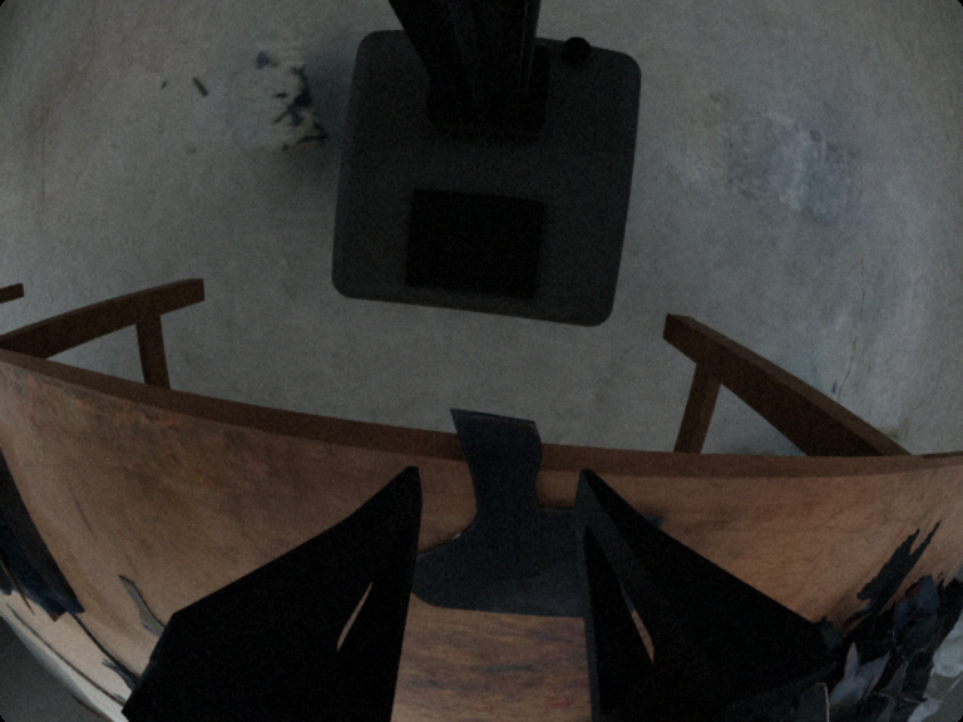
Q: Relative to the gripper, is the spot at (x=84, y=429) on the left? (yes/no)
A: yes
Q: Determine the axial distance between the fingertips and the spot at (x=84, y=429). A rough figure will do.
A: 2 cm ahead.
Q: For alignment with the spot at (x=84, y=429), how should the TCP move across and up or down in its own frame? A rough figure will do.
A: It's 22 cm left and 2 cm down.
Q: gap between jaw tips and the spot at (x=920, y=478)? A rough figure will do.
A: 24 cm away.
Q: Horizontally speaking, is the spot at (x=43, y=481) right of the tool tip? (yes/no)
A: no
